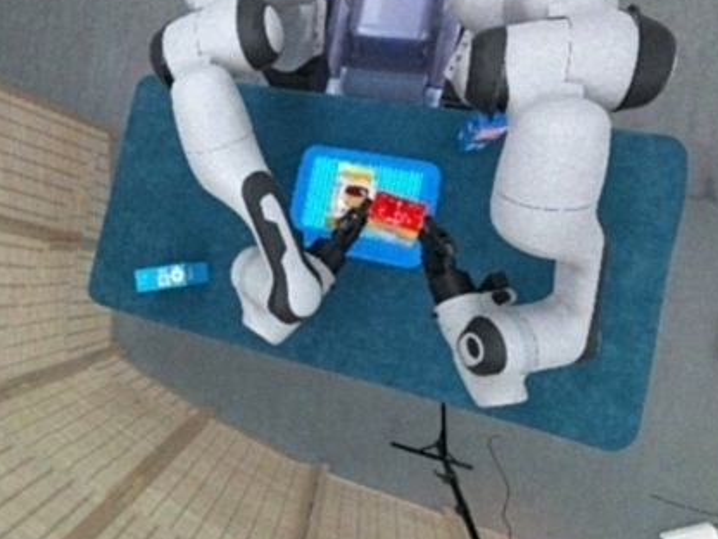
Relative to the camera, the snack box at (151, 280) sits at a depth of 107.0 cm.
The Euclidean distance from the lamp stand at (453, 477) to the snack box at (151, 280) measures 112.8 cm.
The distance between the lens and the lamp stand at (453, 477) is 163.2 cm.
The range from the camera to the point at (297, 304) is 72.2 cm.
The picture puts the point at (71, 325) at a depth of 165.1 cm.
